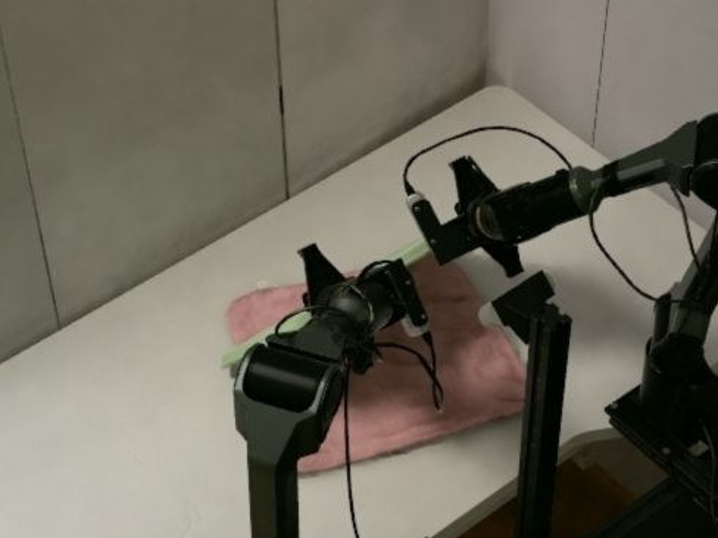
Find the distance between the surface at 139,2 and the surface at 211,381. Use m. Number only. 0.52
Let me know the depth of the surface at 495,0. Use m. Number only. 2.72
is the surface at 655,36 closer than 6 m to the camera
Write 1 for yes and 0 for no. 1
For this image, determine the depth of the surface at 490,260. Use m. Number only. 2.54
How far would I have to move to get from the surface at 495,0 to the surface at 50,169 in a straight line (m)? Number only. 0.80
